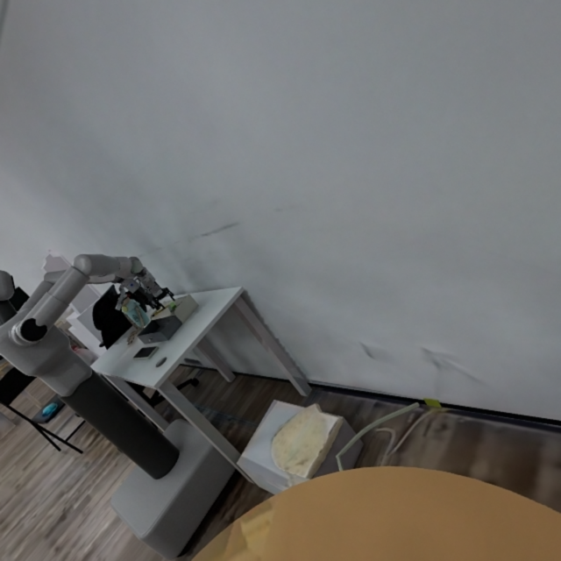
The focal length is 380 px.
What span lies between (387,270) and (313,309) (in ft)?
1.539

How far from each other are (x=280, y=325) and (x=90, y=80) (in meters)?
1.294

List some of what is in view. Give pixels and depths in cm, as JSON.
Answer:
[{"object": "beige cloth", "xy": [314, 435], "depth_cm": 154.3}, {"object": "black folding chair", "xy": [56, 406], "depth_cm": 304.6}, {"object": "box", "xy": [173, 322], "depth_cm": 183.8}, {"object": "pale blue bottle", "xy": [138, 315], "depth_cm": 215.8}]

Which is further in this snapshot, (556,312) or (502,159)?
(556,312)

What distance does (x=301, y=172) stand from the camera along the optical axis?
1.177 m

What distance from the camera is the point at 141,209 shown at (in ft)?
6.179

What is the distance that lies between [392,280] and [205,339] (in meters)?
1.637

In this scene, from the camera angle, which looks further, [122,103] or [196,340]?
[196,340]

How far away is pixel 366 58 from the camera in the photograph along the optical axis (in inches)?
33.83

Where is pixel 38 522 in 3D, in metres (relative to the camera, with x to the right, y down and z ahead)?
(-1.664, 1.664, 2.622)

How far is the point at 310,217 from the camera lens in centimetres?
128.7

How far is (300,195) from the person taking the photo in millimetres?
1247

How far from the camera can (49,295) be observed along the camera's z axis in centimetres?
138.5

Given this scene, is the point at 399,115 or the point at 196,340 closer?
the point at 399,115

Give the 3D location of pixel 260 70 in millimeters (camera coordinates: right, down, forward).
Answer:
(-53, -563, 1023)

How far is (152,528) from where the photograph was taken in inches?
63.36

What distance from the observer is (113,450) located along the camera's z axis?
2837 millimetres

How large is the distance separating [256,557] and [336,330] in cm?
104.5
